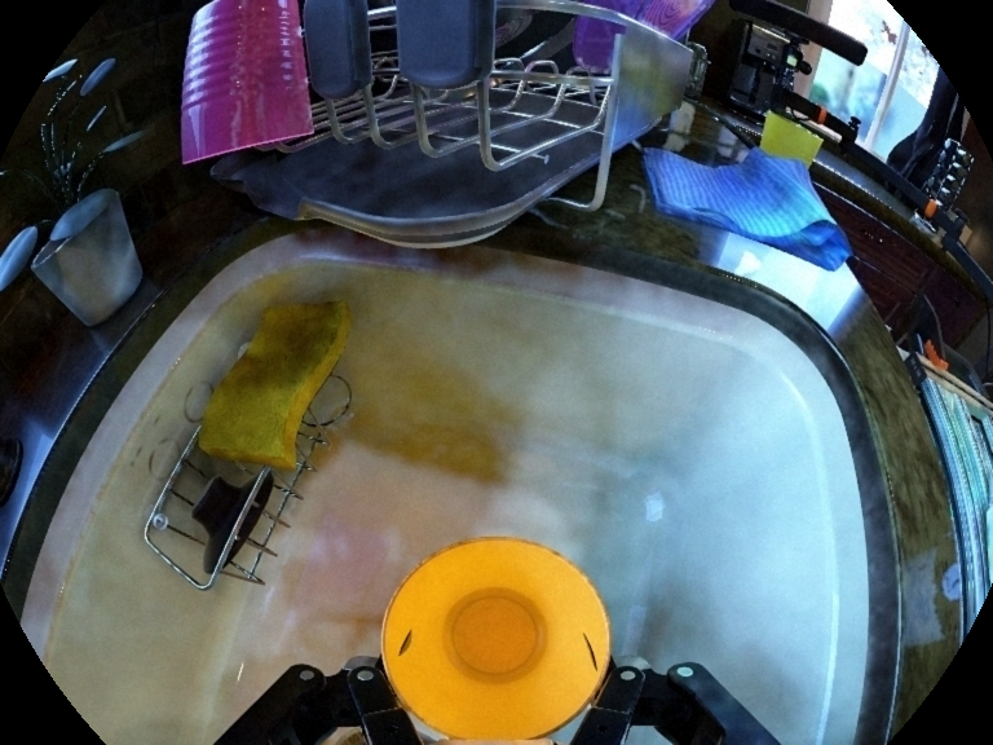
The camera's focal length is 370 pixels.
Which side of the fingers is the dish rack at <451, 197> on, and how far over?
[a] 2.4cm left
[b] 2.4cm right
a
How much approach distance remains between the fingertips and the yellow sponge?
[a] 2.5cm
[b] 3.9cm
b
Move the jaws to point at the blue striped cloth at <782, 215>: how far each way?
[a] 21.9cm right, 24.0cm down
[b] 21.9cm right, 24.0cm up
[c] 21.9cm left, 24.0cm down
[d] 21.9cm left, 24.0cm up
b
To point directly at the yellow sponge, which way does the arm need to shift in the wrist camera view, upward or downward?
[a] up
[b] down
a
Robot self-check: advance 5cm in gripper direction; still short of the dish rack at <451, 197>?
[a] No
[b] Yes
a
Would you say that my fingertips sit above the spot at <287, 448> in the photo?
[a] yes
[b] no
b
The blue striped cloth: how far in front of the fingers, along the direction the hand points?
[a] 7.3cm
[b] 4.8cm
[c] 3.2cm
b
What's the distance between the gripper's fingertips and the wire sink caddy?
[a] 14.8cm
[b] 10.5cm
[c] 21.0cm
c
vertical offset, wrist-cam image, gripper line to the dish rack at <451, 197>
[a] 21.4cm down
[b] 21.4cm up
b
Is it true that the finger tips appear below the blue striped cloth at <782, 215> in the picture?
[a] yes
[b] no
a
